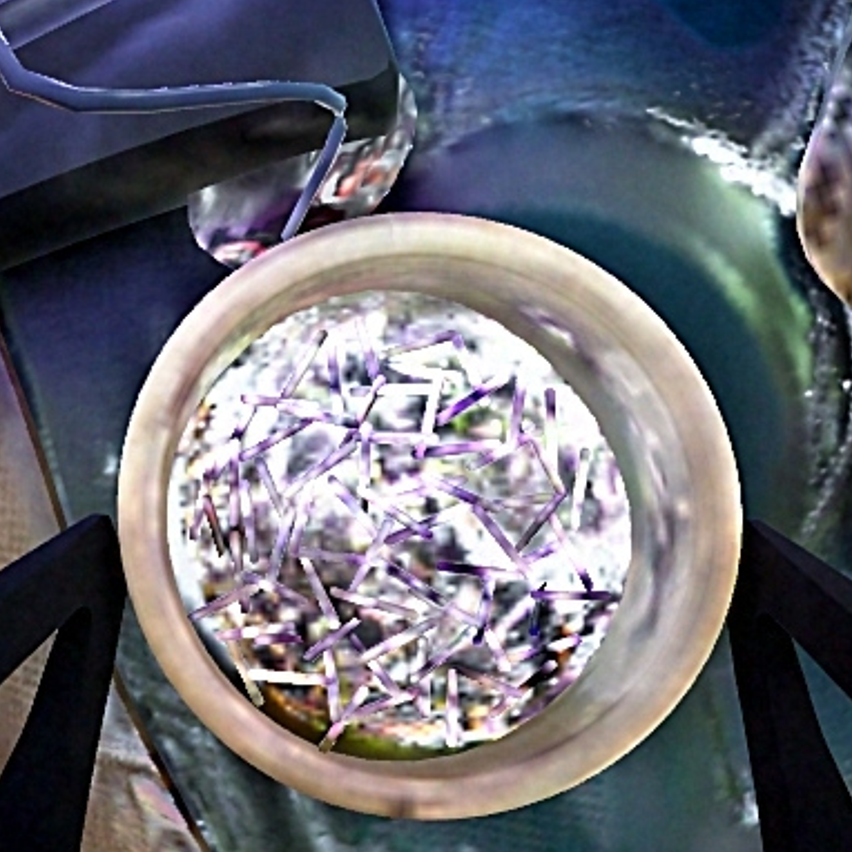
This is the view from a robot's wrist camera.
Can you estimate how wide the metal pins @ [250, 594] actually is?
[A] 0.125 m
[B] 0.043 m
[C] 0.073 m
Answer: C
